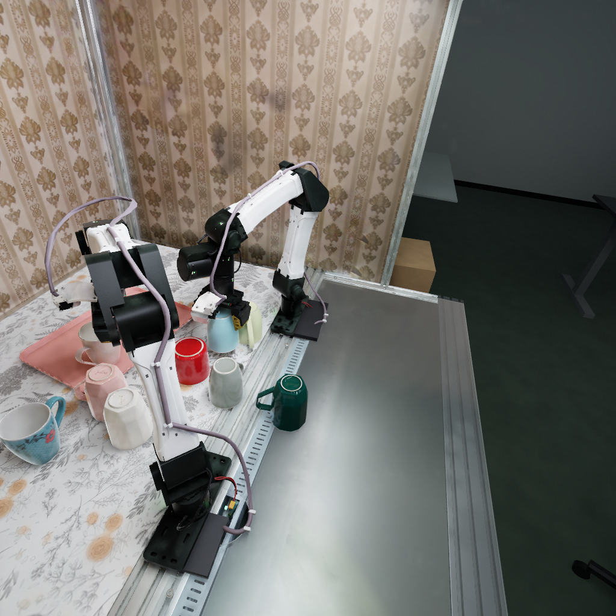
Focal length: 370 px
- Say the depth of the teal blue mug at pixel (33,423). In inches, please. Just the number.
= 28.5
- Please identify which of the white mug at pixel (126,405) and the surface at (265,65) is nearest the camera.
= white mug at pixel (126,405)
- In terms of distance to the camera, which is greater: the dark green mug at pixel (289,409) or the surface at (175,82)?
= surface at (175,82)
